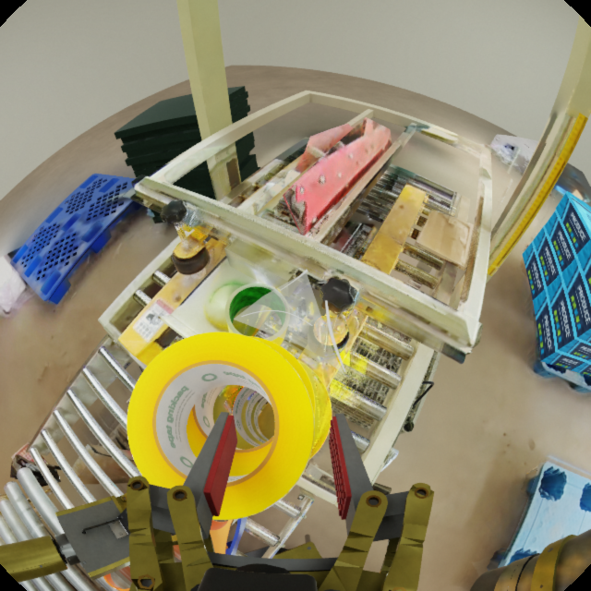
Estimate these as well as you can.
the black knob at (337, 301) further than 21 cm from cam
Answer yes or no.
yes
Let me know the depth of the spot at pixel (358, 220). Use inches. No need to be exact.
Looks like 37 in.
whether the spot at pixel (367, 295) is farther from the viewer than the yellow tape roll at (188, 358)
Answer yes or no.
yes
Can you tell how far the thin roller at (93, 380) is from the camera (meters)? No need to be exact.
About 0.48 m from the camera.
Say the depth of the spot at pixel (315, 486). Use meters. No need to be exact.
I'd estimate 0.40 m.
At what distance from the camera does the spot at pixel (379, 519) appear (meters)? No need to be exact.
About 0.07 m.
